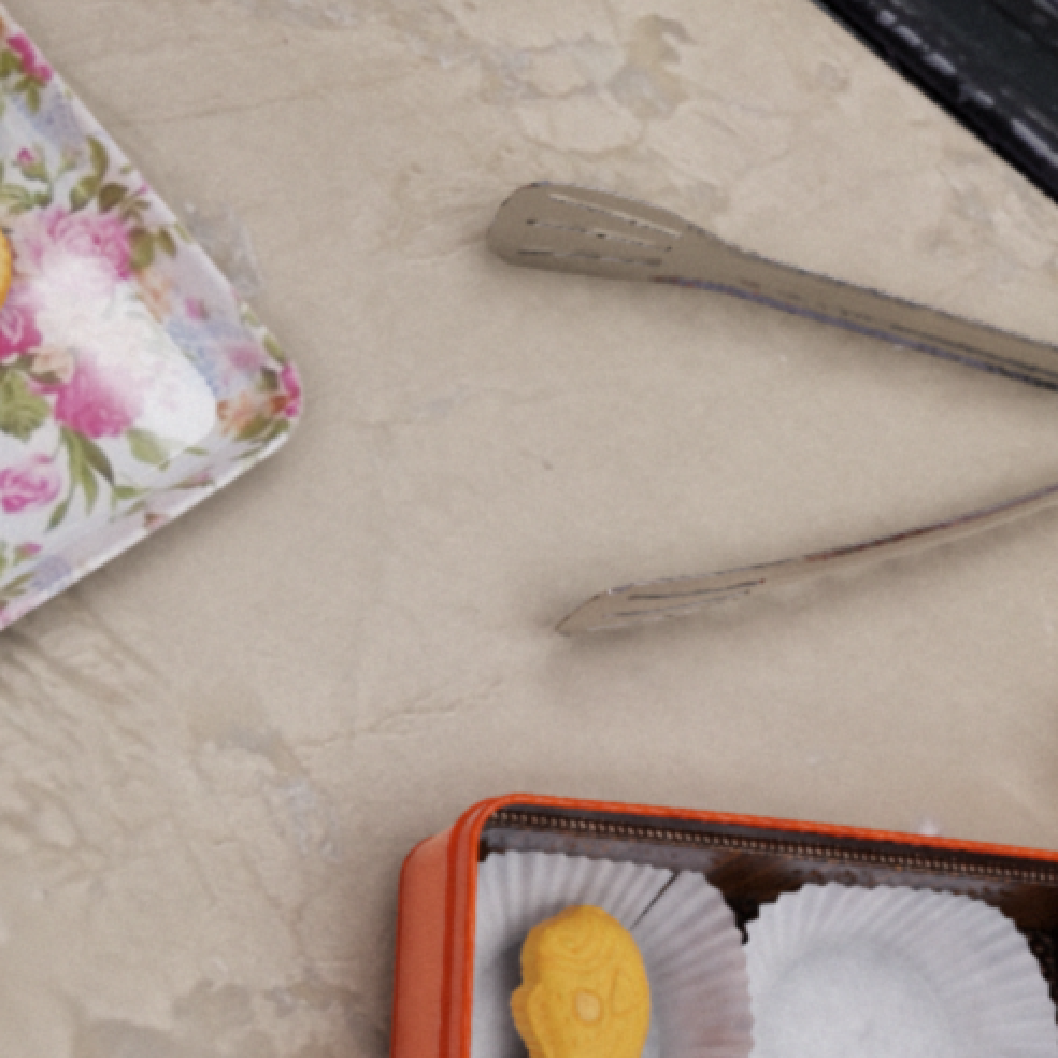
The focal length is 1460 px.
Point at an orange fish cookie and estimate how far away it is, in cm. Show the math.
Position in the image: (583, 975)
Edges: (518, 1031), (642, 1049)
Size in pixels = √((642 - 518)² + (1049 - 1031)²) = 125 px
Physical size ≈ 3.2 cm
Depth = focal length × physical size / size in pixels = 1460 × 3.2 / 125 = 37.4 cm
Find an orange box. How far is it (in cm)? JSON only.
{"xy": [446, 958], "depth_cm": 33.3}
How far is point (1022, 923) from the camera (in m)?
0.413
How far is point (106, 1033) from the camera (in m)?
0.360
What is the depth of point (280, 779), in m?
0.392
